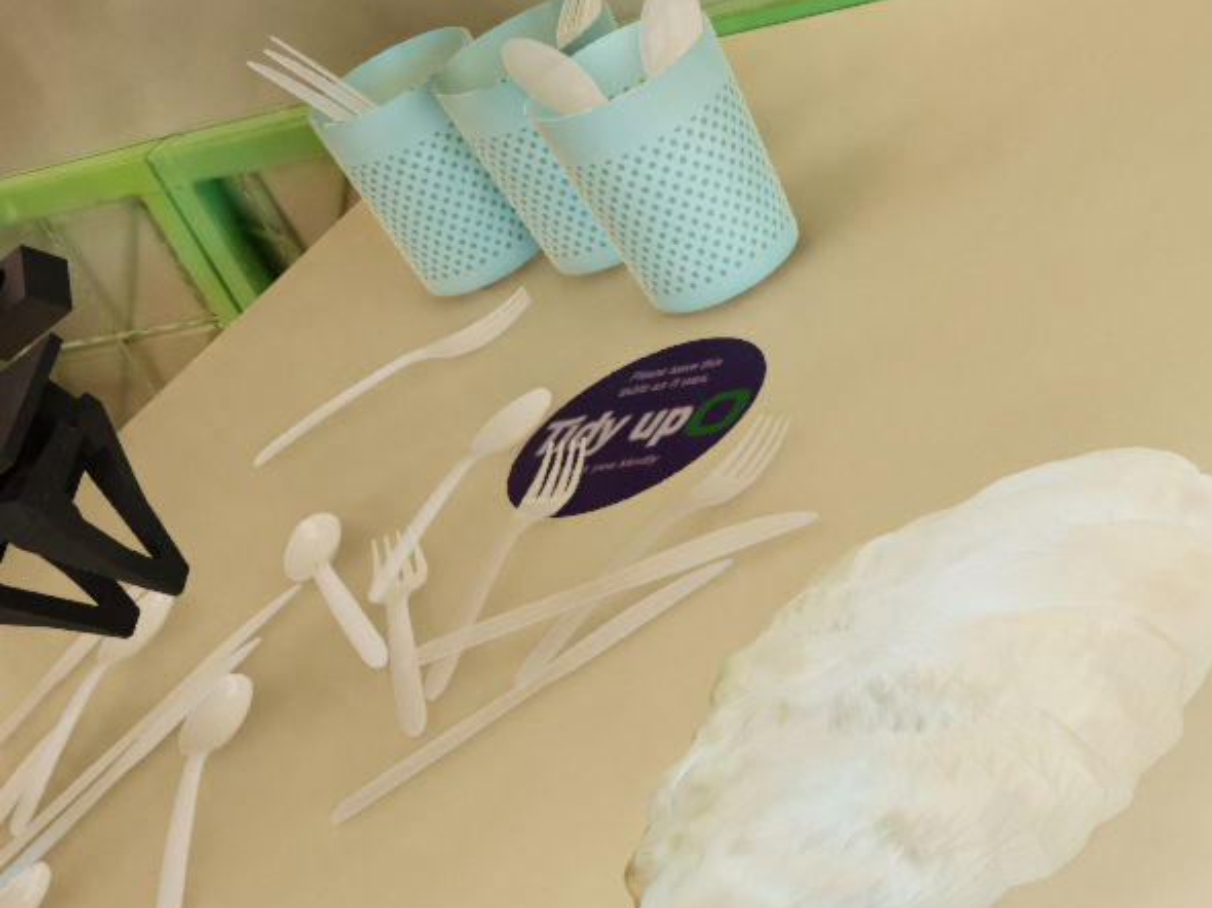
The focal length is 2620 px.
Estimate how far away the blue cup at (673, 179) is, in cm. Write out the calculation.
Real size ≈ 13.7 cm
Opposite edges: (602, 37), (732, 297)
Size in pixels = sqrt((732 - 602)^2 + (297 - 37)^2) = 291 px
Distance = focal length * real size / size in pixels = 2620 * 13.7 / 291 = 123.3 cm
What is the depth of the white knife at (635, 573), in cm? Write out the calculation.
Real size ≈ 16.2 cm
Opposite edges: (402, 660), (804, 511)
Size in pixels = sqrt((804 - 402)^2 + (660 - 511)^2) = 429 px
Distance = focal length * real size / size in pixels = 2620 * 16.2 / 429 = 98.9 cm
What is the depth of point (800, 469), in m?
0.993
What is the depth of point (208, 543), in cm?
119.1
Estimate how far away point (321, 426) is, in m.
1.251
